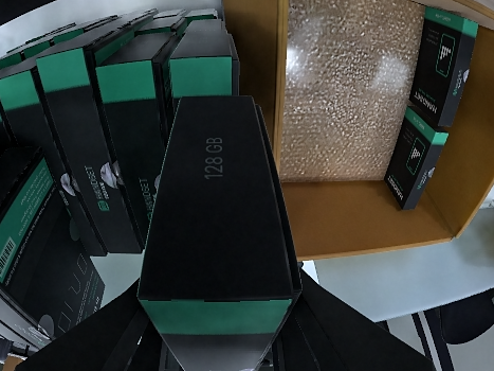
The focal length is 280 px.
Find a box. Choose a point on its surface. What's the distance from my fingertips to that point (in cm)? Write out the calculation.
Where the fingertips would meet: pixel (221, 262), depth ≈ 11.3 cm
Box: pixel (217, 322), depth ≈ 7.1 cm
Ahead = object depth - fingertip depth = 7.1 - 11.3 = -4.2 cm
Right of the fingertips ≈ -0.1 cm
Down from the fingertips ≈ 0.8 cm
Distance = √(ahead² + right² + down²) = √((-4.2)² + (-0.1)² + 0.8²) = 4.3 cm
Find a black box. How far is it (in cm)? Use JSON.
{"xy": [437, 37], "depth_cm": 31.5}
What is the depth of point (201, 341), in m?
0.085
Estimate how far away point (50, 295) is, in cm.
18.5
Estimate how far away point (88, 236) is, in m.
0.253
